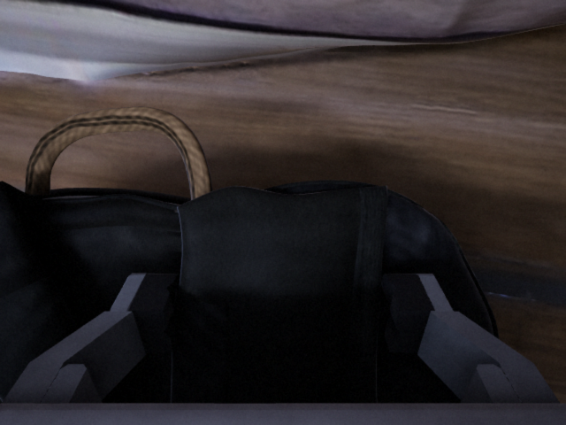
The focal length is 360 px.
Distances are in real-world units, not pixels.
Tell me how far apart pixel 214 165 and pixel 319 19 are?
4.39 inches

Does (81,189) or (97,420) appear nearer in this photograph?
(97,420)

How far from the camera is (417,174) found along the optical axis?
22.3 cm

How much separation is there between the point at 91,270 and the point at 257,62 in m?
0.172

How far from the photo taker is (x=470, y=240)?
217mm

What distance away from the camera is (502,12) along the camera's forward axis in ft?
0.506

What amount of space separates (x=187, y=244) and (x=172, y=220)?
1.7 centimetres

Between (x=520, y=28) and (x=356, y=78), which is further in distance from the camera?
(x=356, y=78)

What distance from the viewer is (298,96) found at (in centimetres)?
23.6

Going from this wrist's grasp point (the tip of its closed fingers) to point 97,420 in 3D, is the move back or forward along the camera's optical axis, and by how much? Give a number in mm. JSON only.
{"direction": "back", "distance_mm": 54}

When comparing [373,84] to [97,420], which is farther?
[373,84]

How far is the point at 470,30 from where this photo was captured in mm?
166

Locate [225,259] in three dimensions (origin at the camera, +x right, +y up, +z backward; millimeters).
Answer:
(-17, -14, -105)

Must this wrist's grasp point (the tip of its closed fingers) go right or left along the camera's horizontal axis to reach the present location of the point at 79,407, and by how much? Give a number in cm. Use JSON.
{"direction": "left", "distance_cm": 3.7}

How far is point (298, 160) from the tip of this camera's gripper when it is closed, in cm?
13.1

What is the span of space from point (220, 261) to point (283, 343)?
30 mm

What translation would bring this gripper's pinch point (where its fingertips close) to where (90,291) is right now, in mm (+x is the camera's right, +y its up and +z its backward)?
(-71, -6, -16)

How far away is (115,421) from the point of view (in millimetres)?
63

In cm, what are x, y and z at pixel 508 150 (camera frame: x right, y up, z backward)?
(13.6, 3.8, -21.6)

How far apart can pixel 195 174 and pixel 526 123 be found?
205 mm

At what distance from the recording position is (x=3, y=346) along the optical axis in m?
0.112

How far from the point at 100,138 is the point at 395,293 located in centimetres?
23.6

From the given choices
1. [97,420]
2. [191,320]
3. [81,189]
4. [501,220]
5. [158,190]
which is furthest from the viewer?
[158,190]

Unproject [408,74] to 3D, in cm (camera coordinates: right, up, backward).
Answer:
(7.9, 8.7, -22.6)

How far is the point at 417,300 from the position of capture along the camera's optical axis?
0.100 meters

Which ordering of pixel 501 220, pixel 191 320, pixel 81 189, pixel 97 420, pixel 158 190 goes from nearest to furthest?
pixel 97 420
pixel 191 320
pixel 81 189
pixel 501 220
pixel 158 190

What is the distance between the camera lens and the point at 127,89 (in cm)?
25.4
